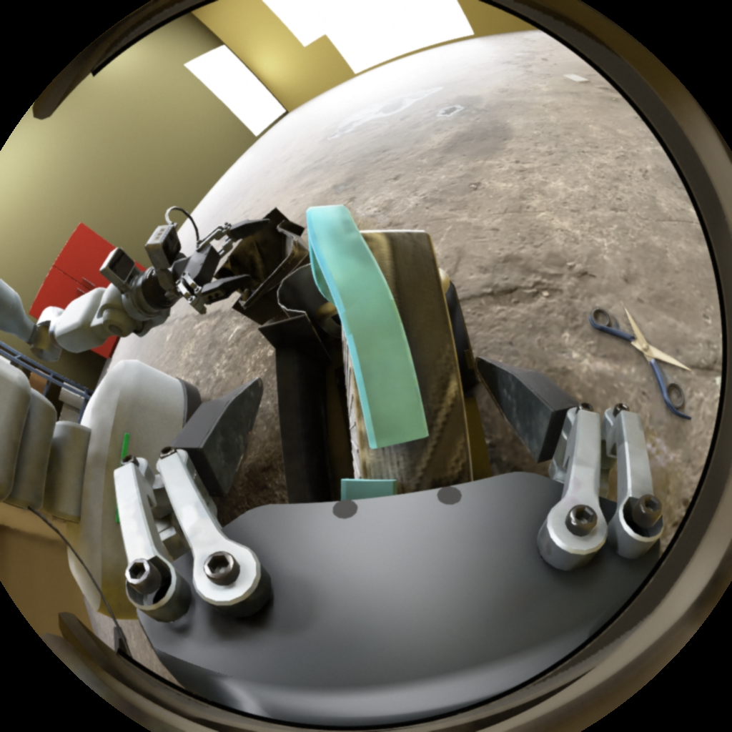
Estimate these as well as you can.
From the camera's point of view, is the blue handled scissors at (656, 353) or the brown rectangular block at (387, 411) farther away? Use a full sentence.
From the camera's viewpoint, the farther of the brown rectangular block at (387, 411) and the blue handled scissors at (656, 353) is the blue handled scissors.
Out of the spot at pixel (680, 449) and the spot at pixel (284, 541), which one is the farther away? Use a full sentence.
Comparing the spot at pixel (680, 449) with the spot at pixel (284, 541), the object at greater depth is the spot at pixel (680, 449).
Quick one: depth of the spot at pixel (268, 263), in centimetres? Use a full sentence.
The spot at pixel (268, 263) has a depth from the camera of 70.3 cm.
